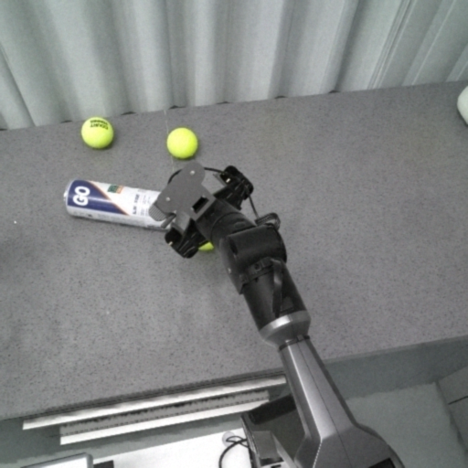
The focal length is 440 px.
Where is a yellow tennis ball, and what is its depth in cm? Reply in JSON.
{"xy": [183, 143], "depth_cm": 95.8}
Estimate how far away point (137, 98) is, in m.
1.058
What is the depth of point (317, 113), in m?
1.112
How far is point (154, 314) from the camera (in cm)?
81.7
